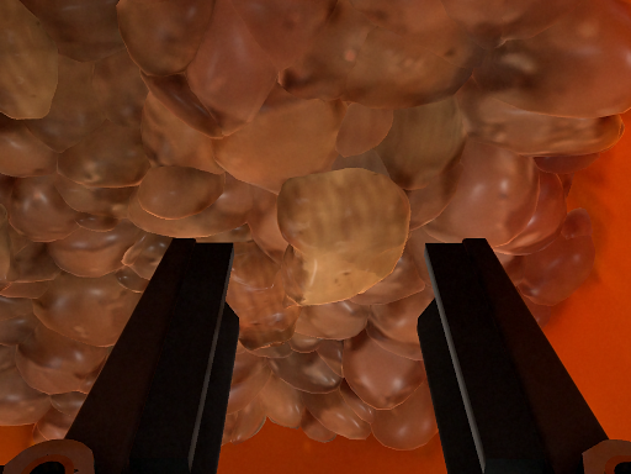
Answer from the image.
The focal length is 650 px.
the spot at (553, 98) observed depth ... 12.7 cm
the spot at (500, 247) camera range ... 17.4 cm
the spot at (274, 149) range from camera ... 14.0 cm
